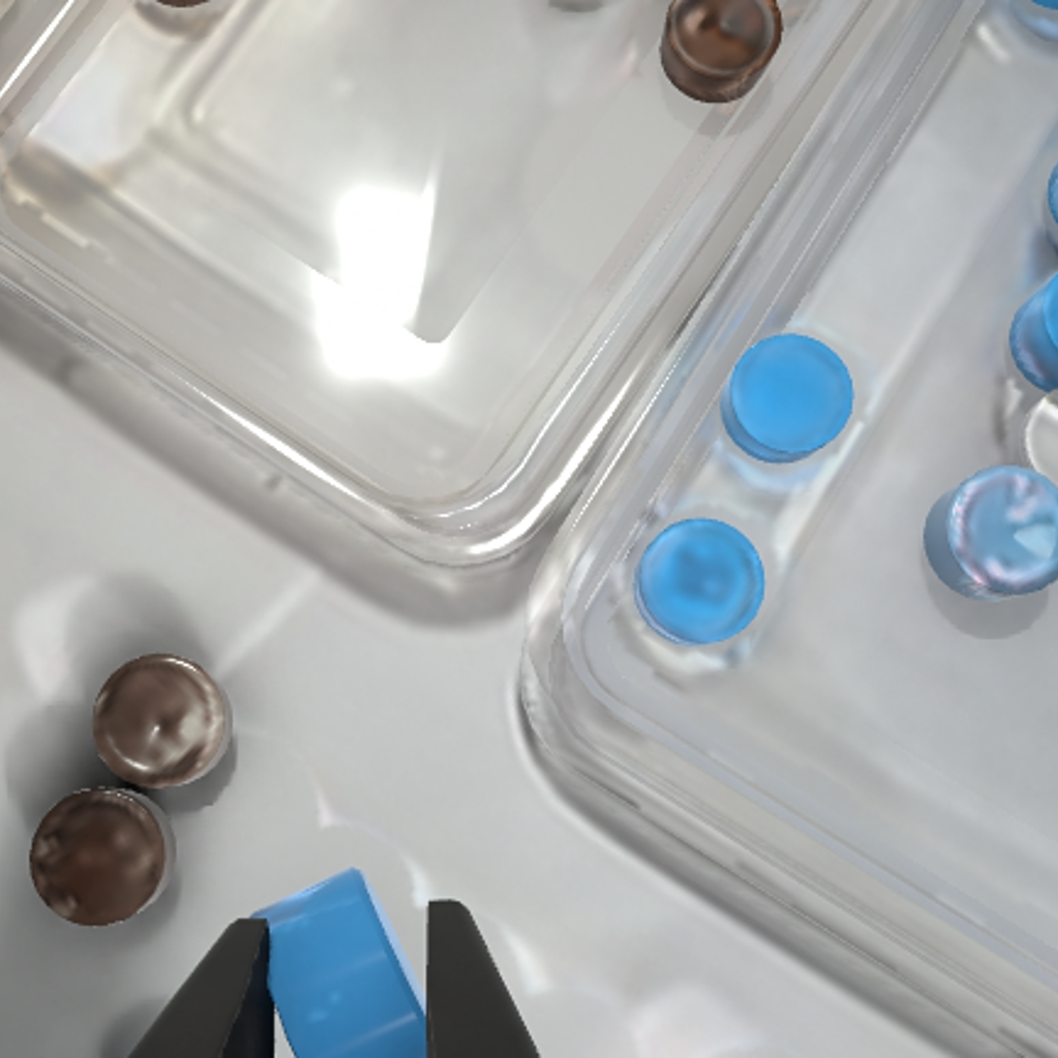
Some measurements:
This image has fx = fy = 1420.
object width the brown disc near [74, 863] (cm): 2.1
